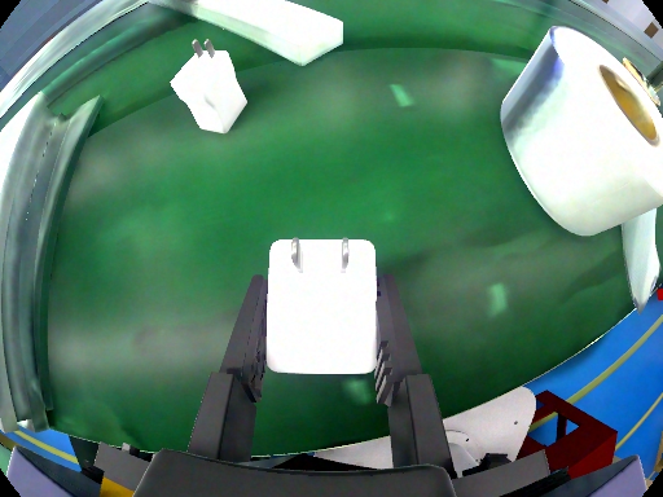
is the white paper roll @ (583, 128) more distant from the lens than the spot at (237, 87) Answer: no
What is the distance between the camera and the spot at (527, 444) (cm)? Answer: Depth: 55.5 cm.
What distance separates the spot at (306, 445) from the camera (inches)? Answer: Close to 6.1 in.
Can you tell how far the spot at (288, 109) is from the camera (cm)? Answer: About 21.6 cm from the camera.
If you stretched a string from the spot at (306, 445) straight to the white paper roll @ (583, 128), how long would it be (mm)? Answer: Estimated: 288 mm.
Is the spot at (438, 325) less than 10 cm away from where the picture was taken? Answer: no
